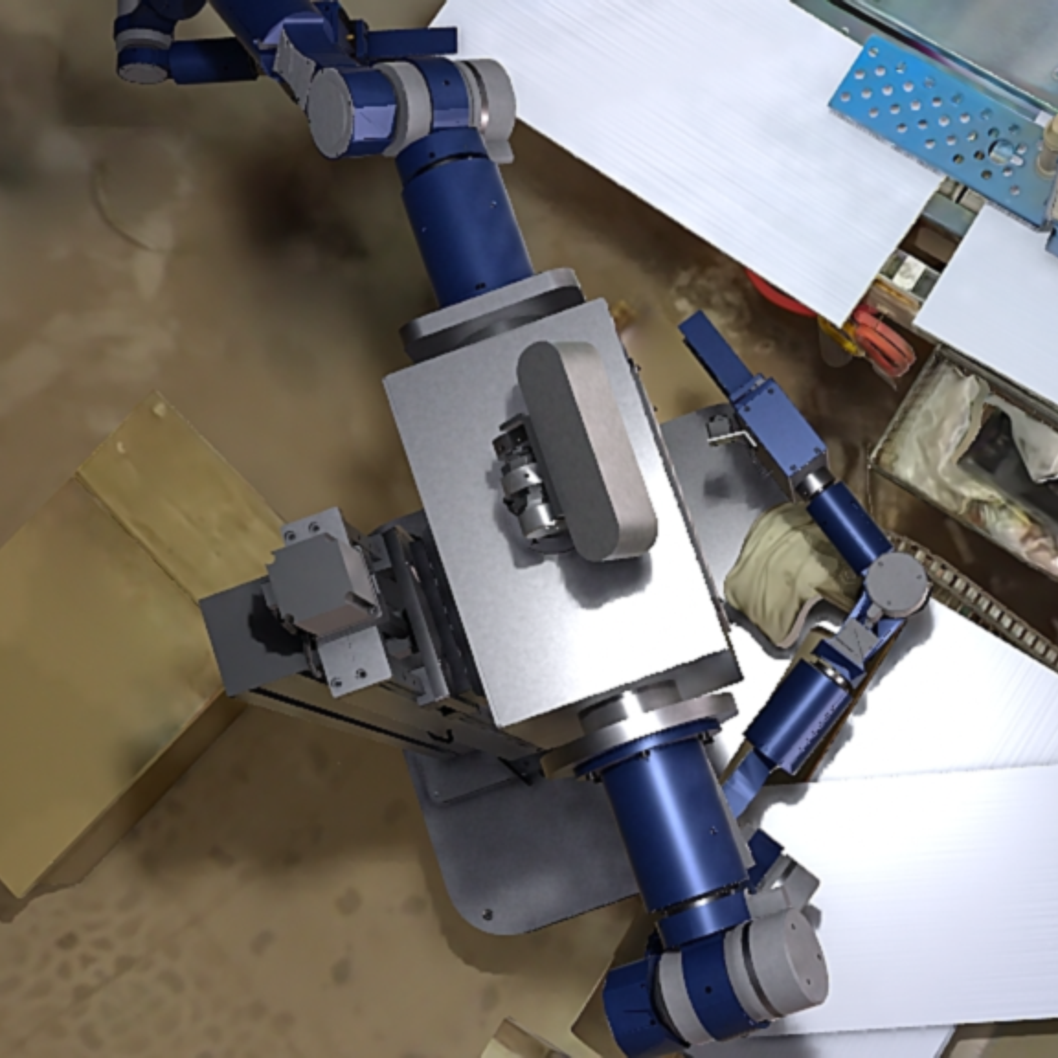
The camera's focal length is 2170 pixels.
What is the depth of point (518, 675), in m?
1.584
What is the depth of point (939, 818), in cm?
208.9
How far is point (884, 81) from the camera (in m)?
2.002
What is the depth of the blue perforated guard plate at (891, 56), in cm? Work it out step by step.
Real size ≈ 8.3 cm
Opposite edges: (932, 167), (977, 90)
Apparent size = √((977 − 932)² + (167 − 90)²) = 89 px
Depth = focal length × real size / apparent size = 2170 × 8.3 / 89 = 202.4 cm
